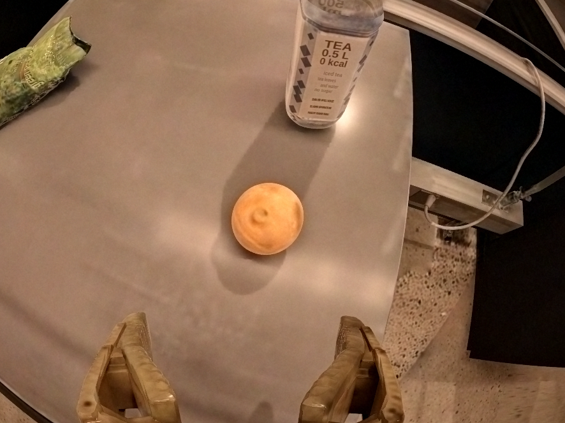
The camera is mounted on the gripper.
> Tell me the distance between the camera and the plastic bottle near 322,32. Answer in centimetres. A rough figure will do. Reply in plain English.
The depth is 18 cm.
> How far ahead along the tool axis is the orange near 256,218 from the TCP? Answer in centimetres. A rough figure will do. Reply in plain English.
6 cm or so.
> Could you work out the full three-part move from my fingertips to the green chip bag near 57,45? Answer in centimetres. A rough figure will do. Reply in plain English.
Head 25 cm to the left, 26 cm up and 17 cm forward.
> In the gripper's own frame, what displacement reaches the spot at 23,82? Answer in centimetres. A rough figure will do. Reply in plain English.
Measured from the fingertips in the gripper frame, the spot at 23,82 lies 29 cm to the left, 21 cm up and 15 cm forward.
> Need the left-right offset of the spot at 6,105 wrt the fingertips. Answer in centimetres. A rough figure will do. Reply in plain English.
About 32 cm to the left.
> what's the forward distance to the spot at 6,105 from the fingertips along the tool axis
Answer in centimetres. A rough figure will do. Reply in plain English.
Approx. 15 cm.
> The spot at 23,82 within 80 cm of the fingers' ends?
yes
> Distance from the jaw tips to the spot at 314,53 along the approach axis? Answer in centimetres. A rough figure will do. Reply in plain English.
6 cm in the pointing direction.
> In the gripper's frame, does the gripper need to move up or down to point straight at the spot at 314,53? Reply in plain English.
In gripper coordinates, pointing straight at the spot at 314,53 requires the gripper to move up.
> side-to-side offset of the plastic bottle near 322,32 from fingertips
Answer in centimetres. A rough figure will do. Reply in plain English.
Should be 5 cm to the right.
